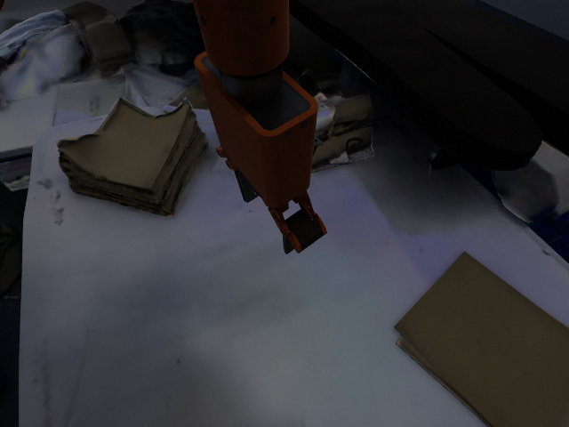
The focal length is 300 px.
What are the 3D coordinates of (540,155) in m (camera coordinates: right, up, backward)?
(0.540, 0.123, -0.624)

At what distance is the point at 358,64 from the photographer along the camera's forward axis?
59.5 cm

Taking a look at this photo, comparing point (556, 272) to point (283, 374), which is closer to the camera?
point (283, 374)

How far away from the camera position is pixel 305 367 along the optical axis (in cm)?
37.0

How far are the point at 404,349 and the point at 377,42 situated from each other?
1.811 feet

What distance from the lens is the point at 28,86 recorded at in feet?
2.452

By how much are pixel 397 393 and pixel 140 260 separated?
395mm

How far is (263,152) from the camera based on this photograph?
0.170 meters

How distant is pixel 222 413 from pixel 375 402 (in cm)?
18.0

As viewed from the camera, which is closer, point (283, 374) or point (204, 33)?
point (204, 33)

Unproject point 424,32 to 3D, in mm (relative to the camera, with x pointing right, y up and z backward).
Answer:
(298, 384, -628)

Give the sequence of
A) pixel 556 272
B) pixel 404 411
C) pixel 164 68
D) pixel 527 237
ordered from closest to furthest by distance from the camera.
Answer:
pixel 404 411 → pixel 556 272 → pixel 527 237 → pixel 164 68

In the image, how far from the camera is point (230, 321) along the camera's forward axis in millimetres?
399

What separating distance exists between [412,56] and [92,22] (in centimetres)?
88.2

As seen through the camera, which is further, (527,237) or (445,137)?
(527,237)

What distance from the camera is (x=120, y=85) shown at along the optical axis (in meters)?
0.783

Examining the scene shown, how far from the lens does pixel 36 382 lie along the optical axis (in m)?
0.344

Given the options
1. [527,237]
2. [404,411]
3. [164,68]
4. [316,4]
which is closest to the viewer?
[404,411]

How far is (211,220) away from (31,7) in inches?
48.78

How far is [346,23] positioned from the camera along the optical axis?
626 millimetres

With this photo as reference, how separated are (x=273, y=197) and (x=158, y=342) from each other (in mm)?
286

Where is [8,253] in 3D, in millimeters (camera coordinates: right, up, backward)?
(-1178, -169, -1261)

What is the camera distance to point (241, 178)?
308 millimetres
